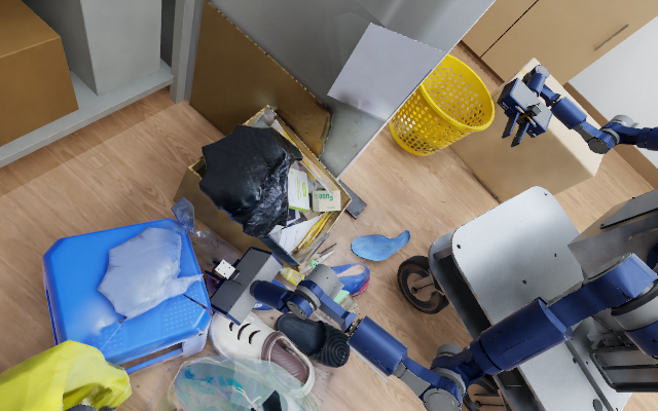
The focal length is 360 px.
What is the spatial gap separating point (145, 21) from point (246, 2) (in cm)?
25.7

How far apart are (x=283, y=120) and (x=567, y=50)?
1.58 meters

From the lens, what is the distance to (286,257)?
848 mm

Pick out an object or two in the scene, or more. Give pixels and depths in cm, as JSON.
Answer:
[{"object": "blue insole", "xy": [365, 245], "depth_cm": 117.1}, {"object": "yellow plastic basket", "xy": [432, 135], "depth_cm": 130.7}, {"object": "cardboard sheet", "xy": [248, 71], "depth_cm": 90.1}, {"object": "black plastic bag", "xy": [259, 185], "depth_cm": 70.4}, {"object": "crumpled blue-grey sheet", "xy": [152, 277], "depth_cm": 59.5}, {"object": "blue plastic stool", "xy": [72, 289], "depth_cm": 58.4}]

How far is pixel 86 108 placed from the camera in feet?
2.90

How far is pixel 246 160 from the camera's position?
0.71 m

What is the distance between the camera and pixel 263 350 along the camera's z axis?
0.83 metres

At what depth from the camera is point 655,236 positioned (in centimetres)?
58.5

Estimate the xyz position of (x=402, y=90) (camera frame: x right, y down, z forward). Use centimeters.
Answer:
(14.7, -22.9, 71.5)

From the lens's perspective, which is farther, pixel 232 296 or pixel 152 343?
pixel 232 296

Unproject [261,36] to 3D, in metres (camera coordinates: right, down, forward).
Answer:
(-0.154, -0.386, 0.817)

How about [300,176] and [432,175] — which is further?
[432,175]

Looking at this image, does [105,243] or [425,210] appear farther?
[425,210]

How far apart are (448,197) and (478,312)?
2.106 feet

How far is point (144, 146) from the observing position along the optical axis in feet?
3.35

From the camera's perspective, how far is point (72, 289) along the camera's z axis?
1.915 feet

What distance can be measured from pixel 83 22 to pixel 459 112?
127.5 cm

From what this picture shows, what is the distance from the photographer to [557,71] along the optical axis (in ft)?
5.90
